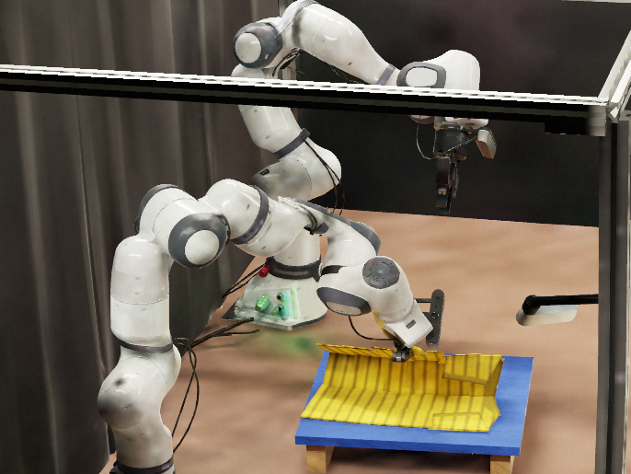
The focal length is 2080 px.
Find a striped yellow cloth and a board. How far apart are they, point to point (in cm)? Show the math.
Striped yellow cloth: pixel (411, 384), depth ≈ 440.6 cm
Board: pixel (318, 451), depth ≈ 432.1 cm
Gap across the image ≈ 24.6 cm
Depth gap = 440.6 − 432.1 = 8.5 cm
Straight-line distance = √(gap across the image² + depth gap²) = √(24.6² + 8.5²) = 26.0 cm
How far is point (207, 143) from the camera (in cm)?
492.2
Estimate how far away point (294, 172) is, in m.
4.820
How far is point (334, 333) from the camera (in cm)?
493.5
